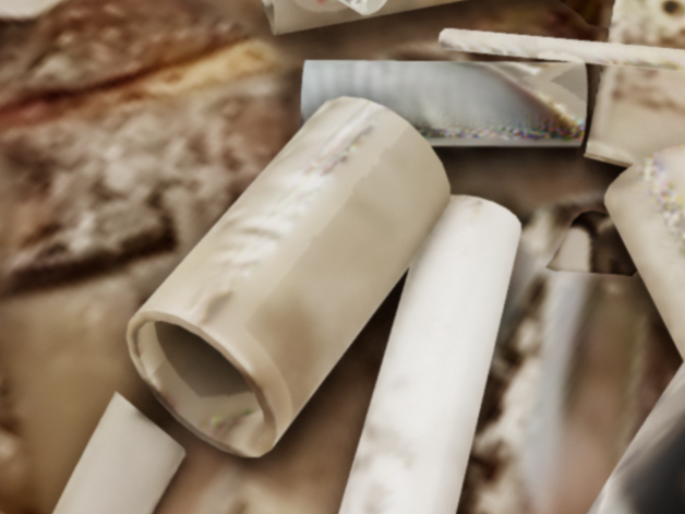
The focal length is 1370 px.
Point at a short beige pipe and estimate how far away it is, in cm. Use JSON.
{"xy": [236, 301], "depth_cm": 22.3}
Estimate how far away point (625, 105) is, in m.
0.286
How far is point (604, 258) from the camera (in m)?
0.269
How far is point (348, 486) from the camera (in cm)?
22.5
